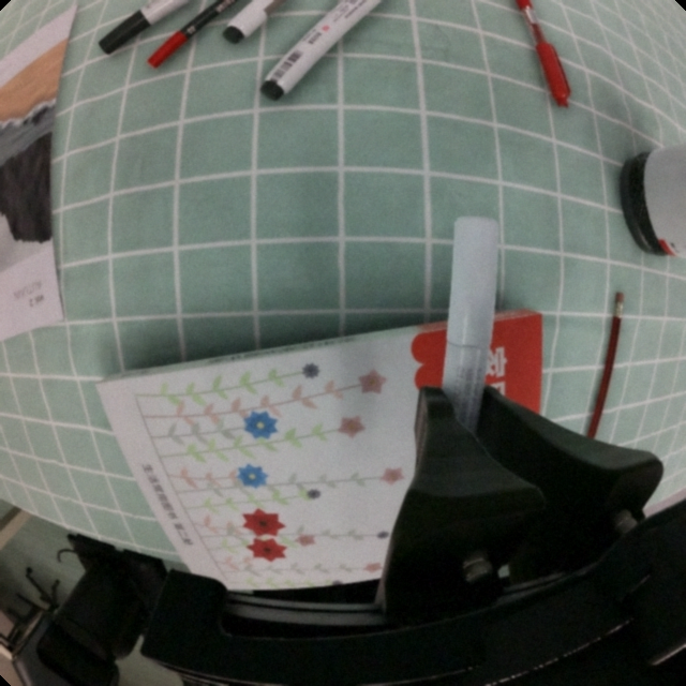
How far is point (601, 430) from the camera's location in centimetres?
20.9

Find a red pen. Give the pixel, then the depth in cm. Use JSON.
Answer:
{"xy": [537, 39], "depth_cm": 12.9}

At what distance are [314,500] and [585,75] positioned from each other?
35.6 cm

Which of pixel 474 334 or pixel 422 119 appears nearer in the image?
pixel 474 334

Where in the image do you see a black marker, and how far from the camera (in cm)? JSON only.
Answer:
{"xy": [194, 26], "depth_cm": 12.1}

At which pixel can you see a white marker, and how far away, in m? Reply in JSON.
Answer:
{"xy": [464, 356], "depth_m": 0.097}

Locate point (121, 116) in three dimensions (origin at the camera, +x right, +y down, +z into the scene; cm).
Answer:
(-14.1, -14.4, 14.0)

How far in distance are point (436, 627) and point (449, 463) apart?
35mm

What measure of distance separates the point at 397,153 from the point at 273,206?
74mm

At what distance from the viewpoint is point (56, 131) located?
13.5cm

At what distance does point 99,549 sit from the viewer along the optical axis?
24.3cm

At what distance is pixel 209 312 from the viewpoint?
6.85 inches

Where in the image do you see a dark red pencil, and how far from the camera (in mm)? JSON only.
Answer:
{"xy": [598, 409], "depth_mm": 197}

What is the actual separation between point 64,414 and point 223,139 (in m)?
0.226

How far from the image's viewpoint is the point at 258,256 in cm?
16.8

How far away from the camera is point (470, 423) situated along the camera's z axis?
0.336ft

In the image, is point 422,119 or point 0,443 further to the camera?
point 0,443

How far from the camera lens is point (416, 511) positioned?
0.045 meters

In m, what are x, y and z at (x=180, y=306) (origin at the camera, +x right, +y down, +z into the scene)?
(-0.093, -0.021, 0.172)

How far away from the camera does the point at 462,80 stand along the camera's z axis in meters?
0.147

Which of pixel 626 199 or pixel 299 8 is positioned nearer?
pixel 299 8
